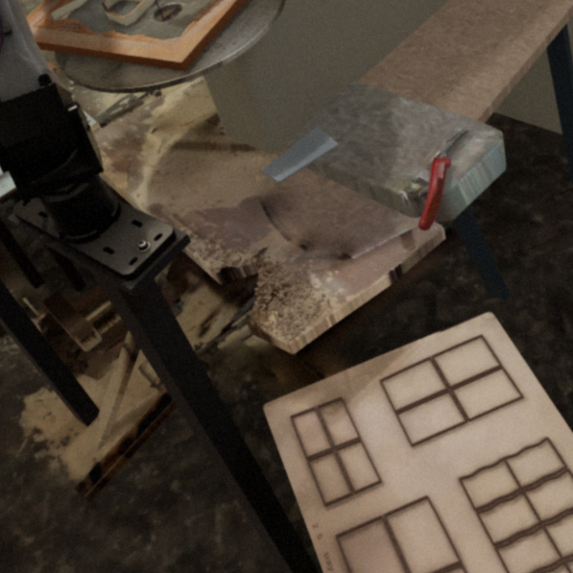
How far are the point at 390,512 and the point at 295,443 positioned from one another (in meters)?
0.152

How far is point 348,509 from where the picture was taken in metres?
1.024

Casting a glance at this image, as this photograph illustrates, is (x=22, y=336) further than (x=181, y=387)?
Yes

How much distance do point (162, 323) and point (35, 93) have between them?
32.3cm

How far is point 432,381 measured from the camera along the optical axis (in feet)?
3.626

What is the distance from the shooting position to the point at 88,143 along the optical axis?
2.658 ft

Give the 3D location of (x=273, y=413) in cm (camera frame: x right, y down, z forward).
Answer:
(-1.7, 16.4, 112.9)

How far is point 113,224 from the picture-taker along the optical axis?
0.869m

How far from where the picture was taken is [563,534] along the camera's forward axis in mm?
950

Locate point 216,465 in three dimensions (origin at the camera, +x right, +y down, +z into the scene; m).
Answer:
(-0.101, 0.257, 1.266)

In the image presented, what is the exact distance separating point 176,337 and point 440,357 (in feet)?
1.140

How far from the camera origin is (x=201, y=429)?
45.67 inches

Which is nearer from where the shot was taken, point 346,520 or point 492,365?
point 346,520

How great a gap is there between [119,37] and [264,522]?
2.509 feet

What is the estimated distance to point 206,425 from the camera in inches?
45.23

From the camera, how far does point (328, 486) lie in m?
1.048

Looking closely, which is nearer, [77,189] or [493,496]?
[77,189]

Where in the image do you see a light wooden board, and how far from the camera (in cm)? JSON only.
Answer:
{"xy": [491, 534], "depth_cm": 96.8}
